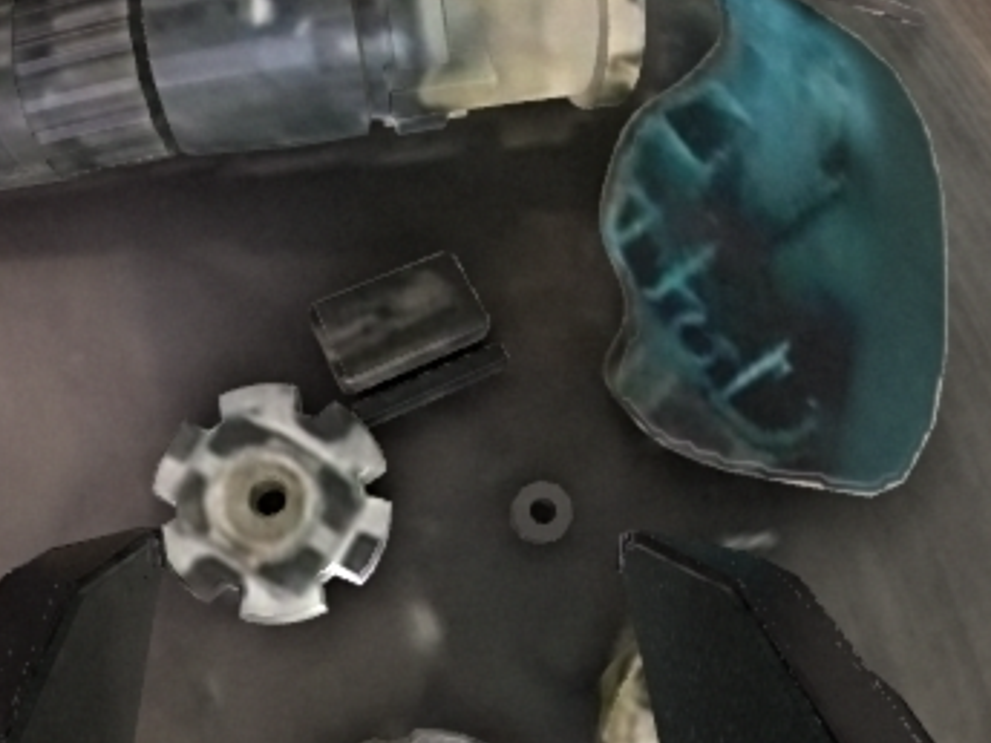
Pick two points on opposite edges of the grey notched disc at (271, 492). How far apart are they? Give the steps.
True span ≈ 4.2 cm
Opposite edges: (247, 386), (301, 618)
Span in the image = sqrt((301 - 247)^2 + (618 - 386)^2) = 238 px
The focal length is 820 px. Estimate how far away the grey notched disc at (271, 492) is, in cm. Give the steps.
Distance = focal length * true span / span in the image = 820 * 4.2 / 238 = 14.5 cm
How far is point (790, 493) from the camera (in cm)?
14.7
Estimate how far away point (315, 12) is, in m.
0.130
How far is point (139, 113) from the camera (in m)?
0.139
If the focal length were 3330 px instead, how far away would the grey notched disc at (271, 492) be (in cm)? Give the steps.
Distance = focal length * true span / span in the image = 3330 * 4.2 / 238 = 58.8 cm
